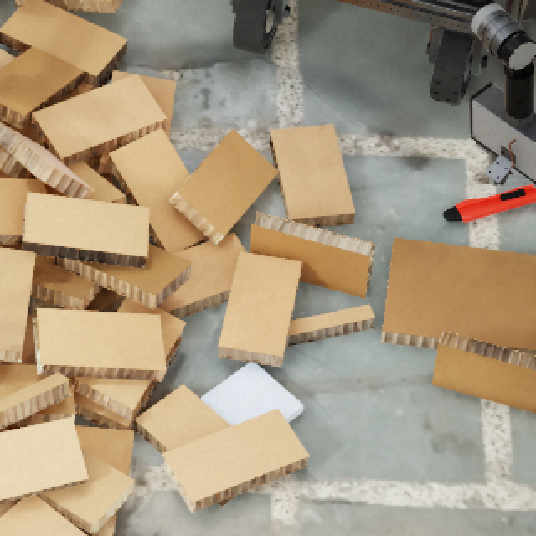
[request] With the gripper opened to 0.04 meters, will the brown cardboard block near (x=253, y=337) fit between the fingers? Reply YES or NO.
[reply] NO.
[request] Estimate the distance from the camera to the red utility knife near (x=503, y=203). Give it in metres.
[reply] About 4.80 meters.
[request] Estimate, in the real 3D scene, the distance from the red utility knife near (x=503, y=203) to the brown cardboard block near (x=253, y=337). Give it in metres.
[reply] About 0.48 meters.
